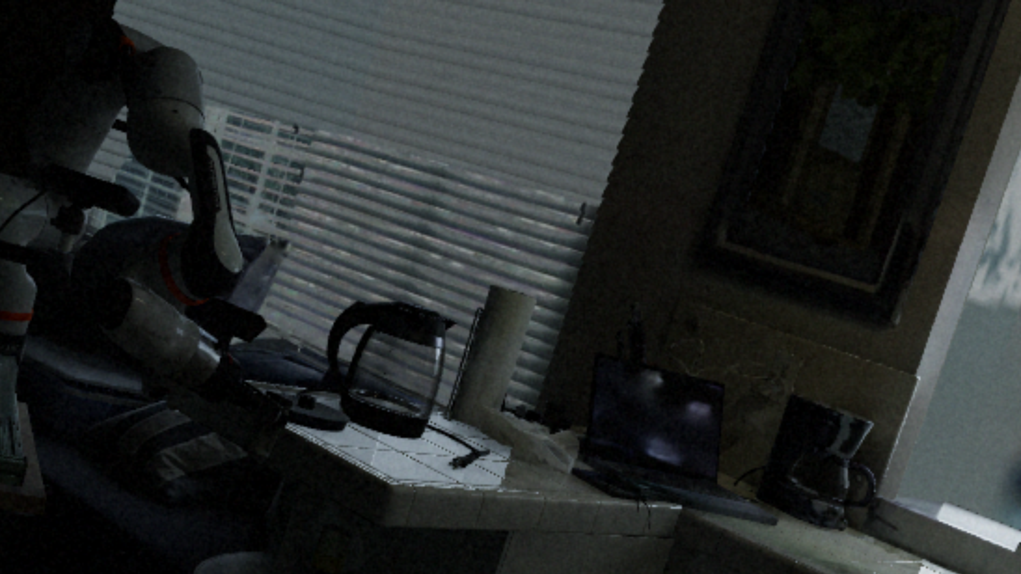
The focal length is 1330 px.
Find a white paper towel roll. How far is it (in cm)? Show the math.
Location: (489, 379)
Edges: (463, 426), (513, 291)
Apparent size = √((513 − 463)² + (426 − 291)²) = 144 px
Actual size ≈ 28.8 cm
Distance from the camera = focal length × actual size / apparent size = 1330 × 28.8 / 144 = 266.0 cm
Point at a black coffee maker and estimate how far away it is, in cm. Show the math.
Location: (820, 483)
Edges: (805, 521), (844, 410)
Apparent size = √((844 − 805)² + (521 − 410)²) = 118 px
Actual size ≈ 24.8 cm
Distance from the camera = focal length × actual size / apparent size = 1330 × 24.8 / 118 = 279.5 cm
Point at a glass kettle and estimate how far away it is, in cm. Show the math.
Location: (390, 356)
Edges: (367, 428), (399, 300)
Apparent size = √((399 − 367)² + (428 − 300)²) = 132 px
Actual size ≈ 23.1 cm
Distance from the camera = focal length × actual size / apparent size = 1330 × 23.1 / 132 = 232.8 cm
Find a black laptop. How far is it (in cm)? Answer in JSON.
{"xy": [628, 448], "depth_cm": 271.9}
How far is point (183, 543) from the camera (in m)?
3.034
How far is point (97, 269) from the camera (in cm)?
374.3
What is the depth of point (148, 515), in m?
3.150
